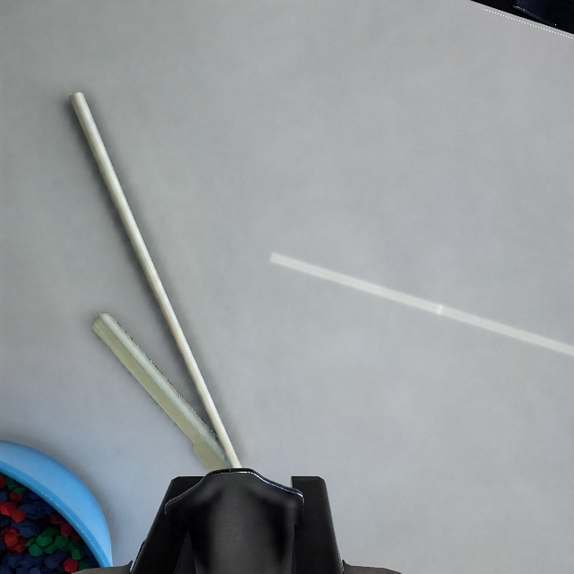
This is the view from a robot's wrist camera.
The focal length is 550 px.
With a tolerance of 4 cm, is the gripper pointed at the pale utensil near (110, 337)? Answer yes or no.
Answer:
no
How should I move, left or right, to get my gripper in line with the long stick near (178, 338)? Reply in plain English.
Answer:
The long stick near (178, 338) lies to the gripper's left.
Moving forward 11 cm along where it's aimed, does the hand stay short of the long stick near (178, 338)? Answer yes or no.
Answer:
yes
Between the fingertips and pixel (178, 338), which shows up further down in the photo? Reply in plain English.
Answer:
The fingertips are further down in the photo.
